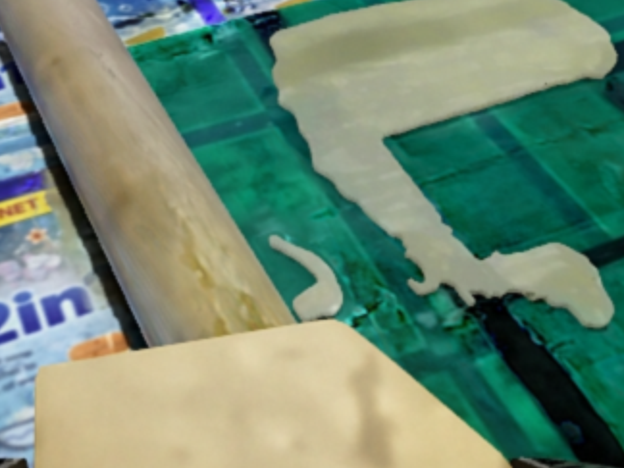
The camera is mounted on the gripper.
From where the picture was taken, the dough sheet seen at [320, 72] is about 379 mm away.
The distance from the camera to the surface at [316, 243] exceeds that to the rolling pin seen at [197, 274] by 68 mm.
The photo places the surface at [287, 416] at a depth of 131 mm.
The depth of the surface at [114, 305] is 291 mm.
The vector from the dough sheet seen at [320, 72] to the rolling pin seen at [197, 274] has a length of 159 mm.
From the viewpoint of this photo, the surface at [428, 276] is 308 mm away.
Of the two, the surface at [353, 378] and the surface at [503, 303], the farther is the surface at [503, 303].
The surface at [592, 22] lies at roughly 422 mm from the camera.
